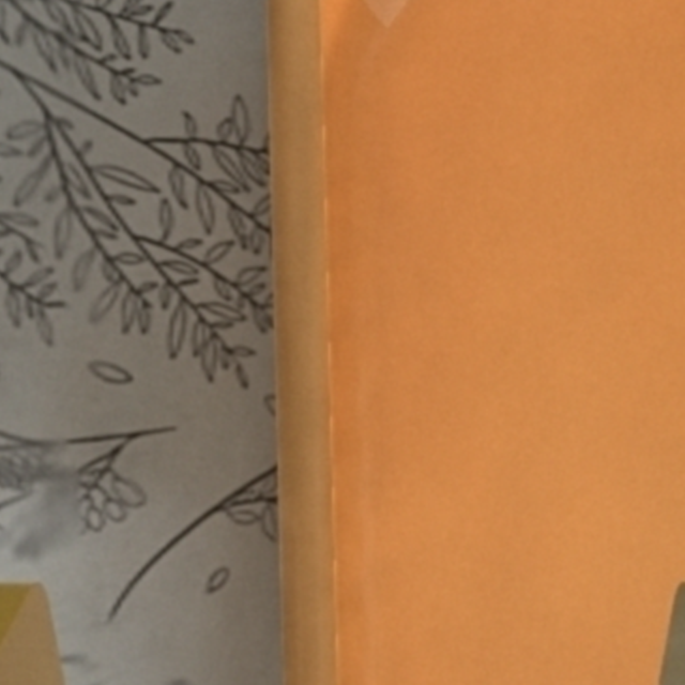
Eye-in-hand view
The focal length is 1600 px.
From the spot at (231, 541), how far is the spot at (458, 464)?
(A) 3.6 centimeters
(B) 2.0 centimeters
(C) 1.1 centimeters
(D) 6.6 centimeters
(A) 3.6 centimeters
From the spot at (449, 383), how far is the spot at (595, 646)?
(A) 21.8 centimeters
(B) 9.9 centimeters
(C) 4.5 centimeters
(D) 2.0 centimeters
(C) 4.5 centimeters
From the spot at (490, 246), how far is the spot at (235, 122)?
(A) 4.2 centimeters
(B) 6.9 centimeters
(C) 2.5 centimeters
(A) 4.2 centimeters
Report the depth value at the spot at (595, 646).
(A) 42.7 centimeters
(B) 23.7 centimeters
(B) 23.7 centimeters
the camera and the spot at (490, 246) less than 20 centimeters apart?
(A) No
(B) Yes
(A) No
